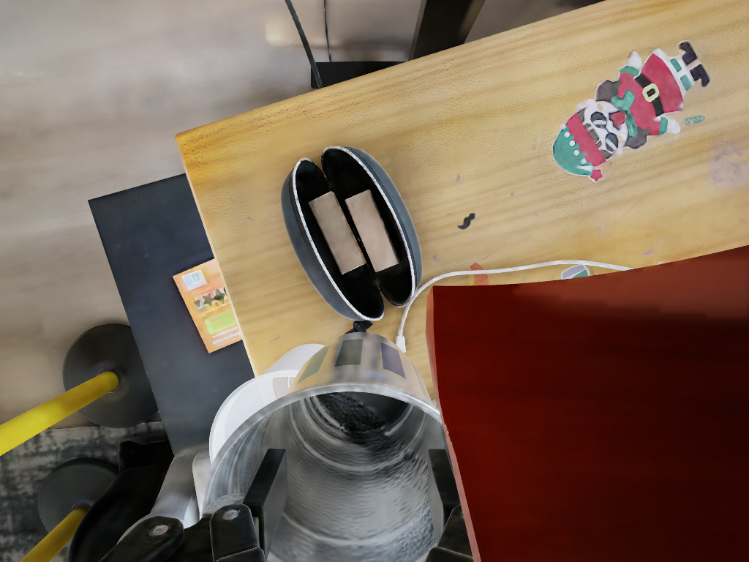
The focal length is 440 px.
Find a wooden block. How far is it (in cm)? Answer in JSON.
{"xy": [339, 227], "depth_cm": 41.2}
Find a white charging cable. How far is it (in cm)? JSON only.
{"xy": [399, 340], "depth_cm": 44.6}
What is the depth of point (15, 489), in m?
1.449
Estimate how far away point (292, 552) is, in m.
0.177
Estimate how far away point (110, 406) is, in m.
1.399
